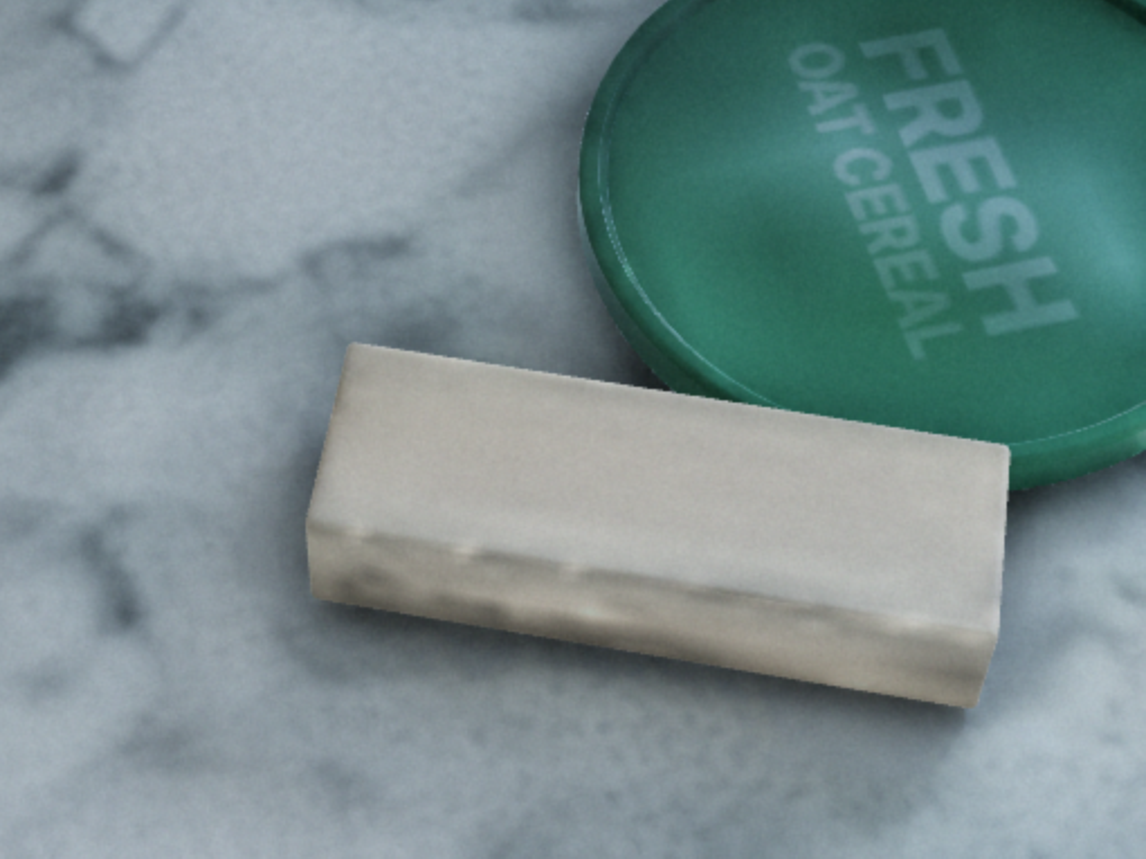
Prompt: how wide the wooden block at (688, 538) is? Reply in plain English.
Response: Around 1.1 inches across.

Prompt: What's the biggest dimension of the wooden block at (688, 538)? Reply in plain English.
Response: Roughly 2.9 inches at its longest.

